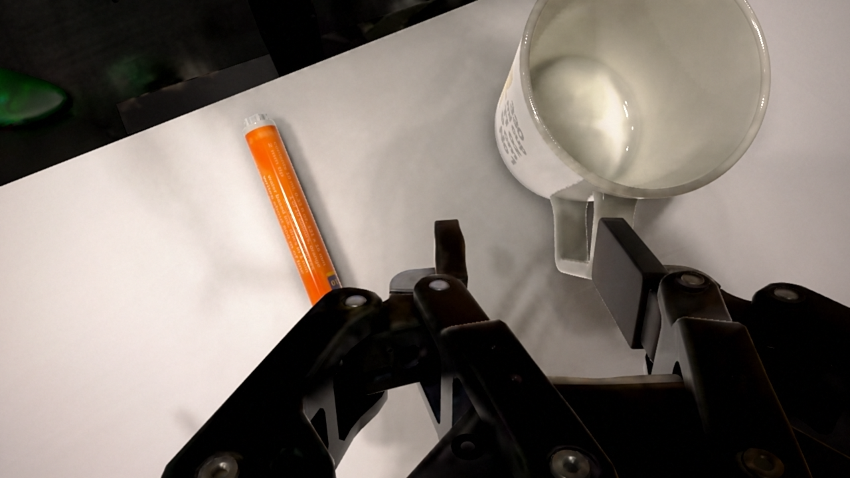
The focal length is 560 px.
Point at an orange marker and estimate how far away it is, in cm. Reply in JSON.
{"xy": [317, 271], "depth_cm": 26.1}
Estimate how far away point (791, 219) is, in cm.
30.2
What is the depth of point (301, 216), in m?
0.263
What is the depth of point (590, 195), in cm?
23.0
